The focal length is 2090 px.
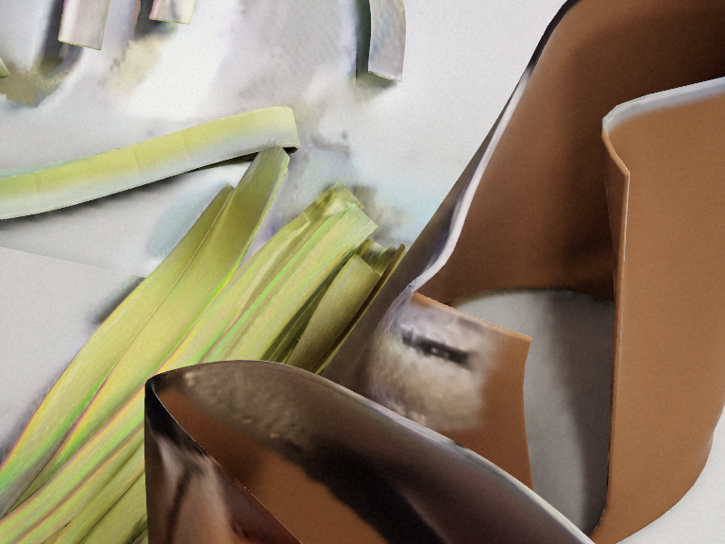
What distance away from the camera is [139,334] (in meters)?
1.380

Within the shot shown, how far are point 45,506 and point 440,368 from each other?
1.030ft

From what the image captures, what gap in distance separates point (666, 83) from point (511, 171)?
109 mm

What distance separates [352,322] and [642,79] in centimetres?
25.8

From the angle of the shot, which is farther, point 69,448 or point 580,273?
point 580,273

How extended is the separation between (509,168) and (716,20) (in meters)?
0.154

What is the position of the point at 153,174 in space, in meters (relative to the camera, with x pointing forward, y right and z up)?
(1.434, -0.144, 0.067)

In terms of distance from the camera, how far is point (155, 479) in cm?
109.9

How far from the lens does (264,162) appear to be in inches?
56.74

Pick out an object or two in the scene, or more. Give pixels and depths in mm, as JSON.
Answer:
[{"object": "yellow-green strip", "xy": [65, 184], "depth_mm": 1429}]

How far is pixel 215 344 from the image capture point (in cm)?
137.4

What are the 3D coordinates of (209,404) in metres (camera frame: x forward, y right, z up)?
(1.130, -0.083, -0.072)

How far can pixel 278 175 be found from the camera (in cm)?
144.3

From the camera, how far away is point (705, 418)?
4.451ft

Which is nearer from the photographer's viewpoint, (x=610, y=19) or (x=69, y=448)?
(x=610, y=19)

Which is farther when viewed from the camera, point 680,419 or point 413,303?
point 680,419

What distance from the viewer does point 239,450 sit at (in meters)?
1.153

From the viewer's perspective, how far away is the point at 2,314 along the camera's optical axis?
1.386m
